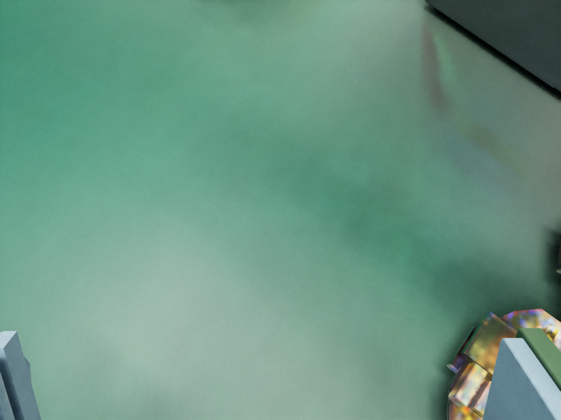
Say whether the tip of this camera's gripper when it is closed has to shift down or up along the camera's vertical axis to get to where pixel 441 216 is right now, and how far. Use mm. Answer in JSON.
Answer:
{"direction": "up", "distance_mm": 28}

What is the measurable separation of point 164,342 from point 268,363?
1.31 inches

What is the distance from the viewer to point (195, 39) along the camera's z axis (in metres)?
0.19

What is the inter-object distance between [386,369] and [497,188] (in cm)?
7.6

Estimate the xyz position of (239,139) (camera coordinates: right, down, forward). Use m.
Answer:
(-0.015, -0.026, 0.175)

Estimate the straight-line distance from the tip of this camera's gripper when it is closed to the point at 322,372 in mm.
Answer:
73

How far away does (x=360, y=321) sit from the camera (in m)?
0.15

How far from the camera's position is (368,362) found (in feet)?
0.49

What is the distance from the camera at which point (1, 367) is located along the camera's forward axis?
0.07 m

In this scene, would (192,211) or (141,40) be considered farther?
(141,40)

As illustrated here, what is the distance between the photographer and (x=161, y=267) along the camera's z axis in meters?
0.16

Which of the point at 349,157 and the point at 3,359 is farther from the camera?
the point at 349,157

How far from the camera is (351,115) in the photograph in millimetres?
180

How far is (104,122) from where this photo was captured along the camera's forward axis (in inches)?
6.95

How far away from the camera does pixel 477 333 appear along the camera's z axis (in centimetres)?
13.5

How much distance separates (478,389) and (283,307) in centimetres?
6.1

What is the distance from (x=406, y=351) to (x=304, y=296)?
0.118 feet

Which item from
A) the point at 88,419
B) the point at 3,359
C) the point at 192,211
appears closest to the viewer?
the point at 3,359

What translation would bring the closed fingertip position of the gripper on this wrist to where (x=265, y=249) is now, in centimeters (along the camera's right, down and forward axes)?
(-0.1, -1.6, 8.1)

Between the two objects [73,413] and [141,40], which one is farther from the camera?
[141,40]

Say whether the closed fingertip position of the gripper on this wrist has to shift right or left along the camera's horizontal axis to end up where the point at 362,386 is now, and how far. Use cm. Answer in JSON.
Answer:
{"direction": "right", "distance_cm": 2.9}

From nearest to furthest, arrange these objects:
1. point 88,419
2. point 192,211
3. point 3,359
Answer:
point 3,359 < point 88,419 < point 192,211

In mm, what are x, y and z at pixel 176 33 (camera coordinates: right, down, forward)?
(-41, -71, 192)

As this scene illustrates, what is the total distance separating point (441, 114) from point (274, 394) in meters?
0.12

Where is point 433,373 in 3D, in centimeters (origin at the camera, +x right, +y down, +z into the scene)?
(4.7, 5.0, 14.8)

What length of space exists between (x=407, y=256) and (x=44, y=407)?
0.12m

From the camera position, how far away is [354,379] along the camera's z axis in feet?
0.48
